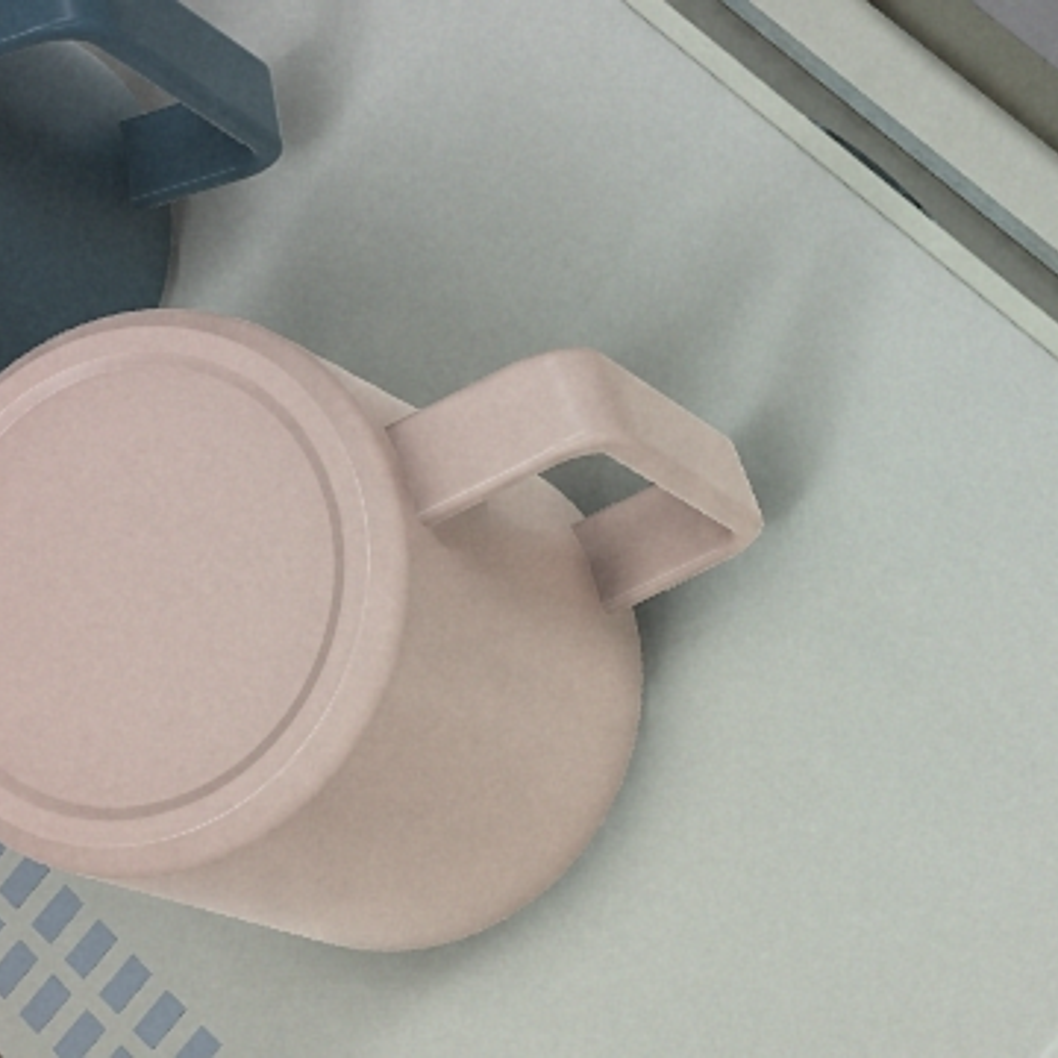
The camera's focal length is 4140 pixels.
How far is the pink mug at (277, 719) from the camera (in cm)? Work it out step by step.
Actual size ≈ 7.7 cm
Endpoints: (225, 913), (370, 382)
Apparent size = √((370 − 225)² + (913 − 382)²) = 550 px
Depth = focal length × actual size / apparent size = 4140 × 7.7 / 550 = 58.0 cm
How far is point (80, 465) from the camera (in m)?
0.57
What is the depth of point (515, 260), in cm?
65.5
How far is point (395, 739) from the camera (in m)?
0.56
